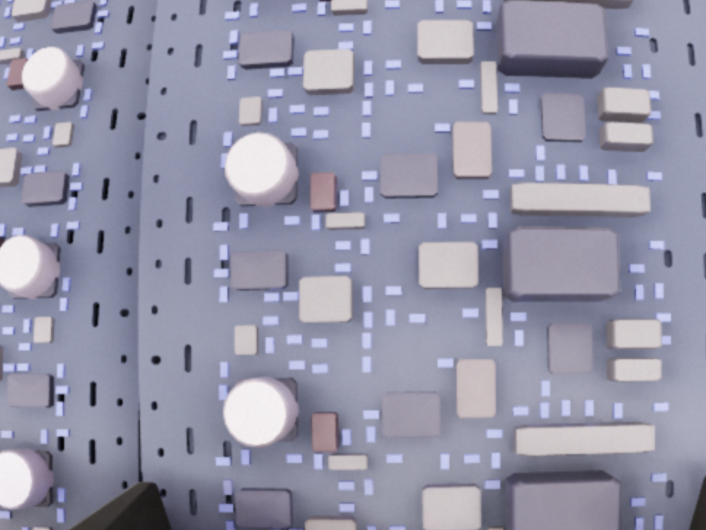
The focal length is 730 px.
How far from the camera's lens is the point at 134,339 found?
0.414 ft

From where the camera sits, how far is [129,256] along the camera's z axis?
130mm

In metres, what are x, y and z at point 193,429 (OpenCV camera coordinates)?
(-0.026, 0.026, 0.116)

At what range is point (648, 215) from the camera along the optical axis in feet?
0.368

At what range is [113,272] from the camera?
0.423 feet

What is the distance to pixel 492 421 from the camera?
0.111m

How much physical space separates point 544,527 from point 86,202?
99 mm

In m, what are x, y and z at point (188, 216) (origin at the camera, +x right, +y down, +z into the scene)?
(-0.028, -0.008, 0.122)

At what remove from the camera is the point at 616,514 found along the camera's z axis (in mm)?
99

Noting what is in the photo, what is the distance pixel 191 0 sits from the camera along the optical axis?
125mm

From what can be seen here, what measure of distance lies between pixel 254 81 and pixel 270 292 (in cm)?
3.6

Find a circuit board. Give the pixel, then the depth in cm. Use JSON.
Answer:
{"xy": [451, 465], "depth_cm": 11.0}

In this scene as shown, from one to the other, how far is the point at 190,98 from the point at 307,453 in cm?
6.2

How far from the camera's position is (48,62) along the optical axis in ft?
0.429
